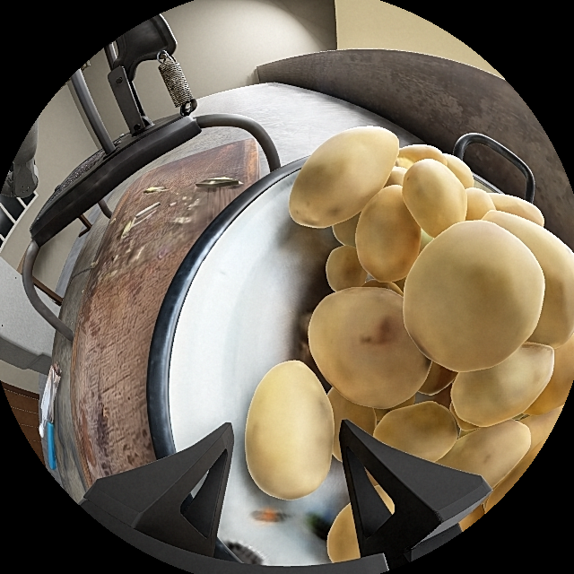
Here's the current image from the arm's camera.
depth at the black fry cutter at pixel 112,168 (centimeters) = 12
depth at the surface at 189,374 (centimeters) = 11
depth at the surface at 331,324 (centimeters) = 12
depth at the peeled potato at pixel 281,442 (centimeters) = 8
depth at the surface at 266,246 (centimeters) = 17
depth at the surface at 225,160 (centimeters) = 31
